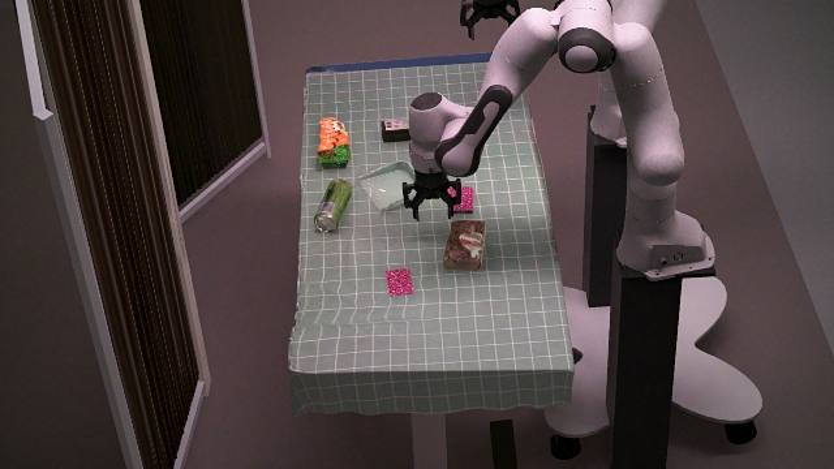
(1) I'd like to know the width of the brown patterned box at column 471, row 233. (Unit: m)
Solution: Approx. 0.08m.
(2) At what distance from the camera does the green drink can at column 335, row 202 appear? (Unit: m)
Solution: Approx. 3.87m.
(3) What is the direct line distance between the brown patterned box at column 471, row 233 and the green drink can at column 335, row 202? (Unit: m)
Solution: Approx. 0.34m.
